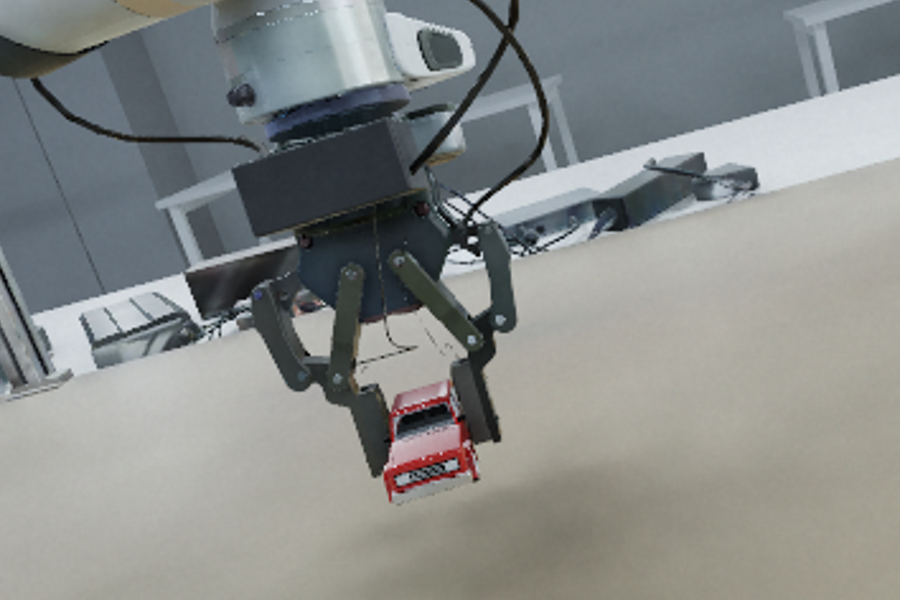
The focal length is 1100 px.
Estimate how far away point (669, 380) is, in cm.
76.4
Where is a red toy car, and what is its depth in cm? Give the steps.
Pixel: (428, 428)
Opposite edges: (389, 451), (465, 429)
Span in pixels = sqrt((465 - 389)**2 + (451 - 429)**2) = 79 px
Actual span ~ 4.1 cm
Distance from the camera = focal length * actual span / span in pixels = 1100 * 4.1 / 79 = 57.1 cm
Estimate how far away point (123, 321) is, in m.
1.496
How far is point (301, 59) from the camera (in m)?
0.532
